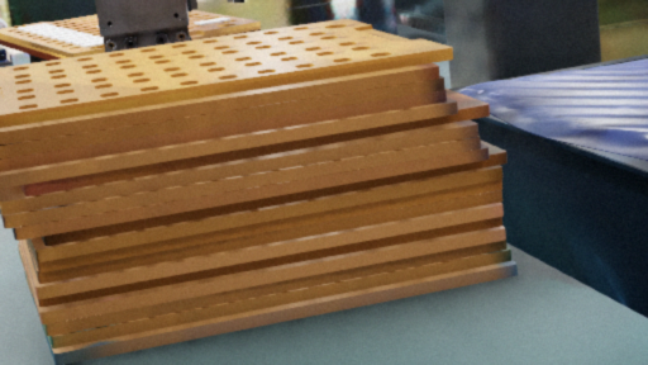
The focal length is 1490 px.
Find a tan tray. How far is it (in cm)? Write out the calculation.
Position in the image: (63, 340)
Edge pixels: (50, 343), (511, 254)
Apparent size = √((511 − 50)² + (343 − 254)²) = 470 px
Real size ≈ 30.8 cm
Depth = focal length × real size ÷ apparent size = 1490 × 30.8 ÷ 470 = 97.6 cm
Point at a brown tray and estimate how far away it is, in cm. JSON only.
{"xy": [429, 209], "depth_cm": 98.2}
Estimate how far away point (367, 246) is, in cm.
97.6
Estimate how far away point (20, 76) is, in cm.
107.1
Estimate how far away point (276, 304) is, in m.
0.960
